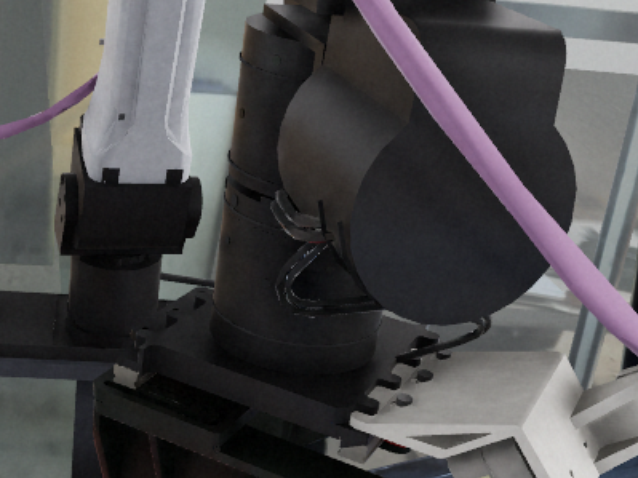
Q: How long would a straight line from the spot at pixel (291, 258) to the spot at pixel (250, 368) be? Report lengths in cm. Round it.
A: 4
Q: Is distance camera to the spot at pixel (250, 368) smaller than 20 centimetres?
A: No.
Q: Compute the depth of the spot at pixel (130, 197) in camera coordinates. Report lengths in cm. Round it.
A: 65
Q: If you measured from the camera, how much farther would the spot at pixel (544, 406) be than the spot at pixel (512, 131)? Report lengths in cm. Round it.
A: 7
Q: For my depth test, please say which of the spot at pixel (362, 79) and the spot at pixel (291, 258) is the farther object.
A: spot at pixel (291, 258)
